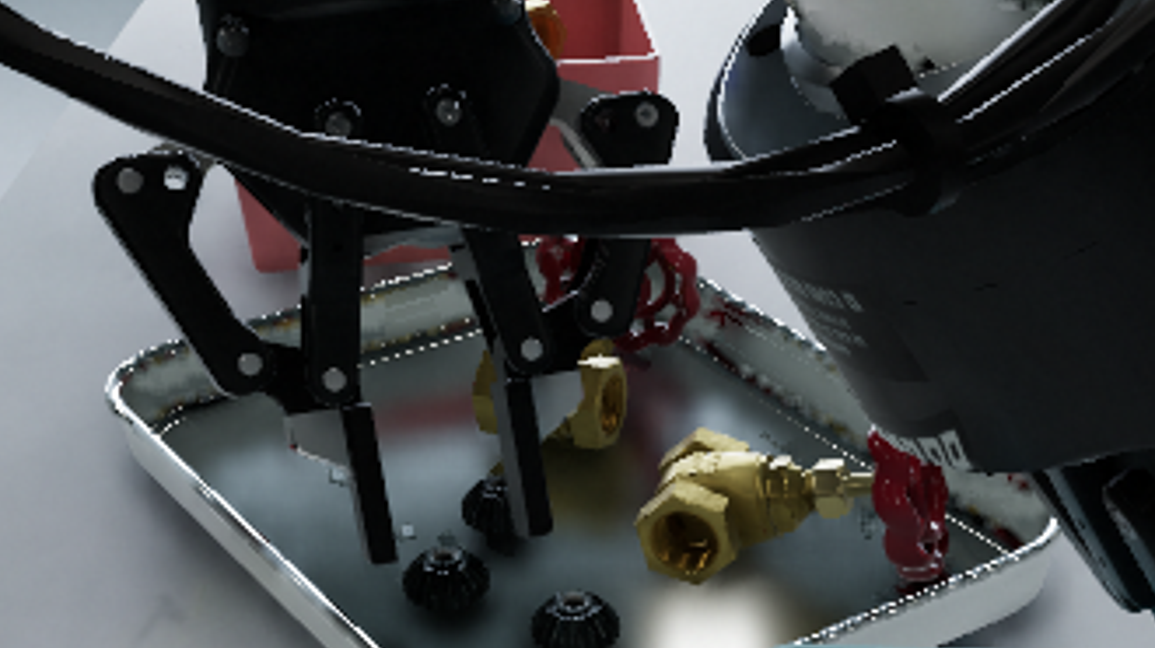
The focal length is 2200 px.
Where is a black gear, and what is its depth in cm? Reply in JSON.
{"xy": [446, 583], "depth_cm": 53.4}
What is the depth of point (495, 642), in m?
0.53
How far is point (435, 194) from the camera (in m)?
0.18
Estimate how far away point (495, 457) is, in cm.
60.3
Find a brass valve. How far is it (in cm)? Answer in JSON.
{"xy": [705, 492], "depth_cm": 53.9}
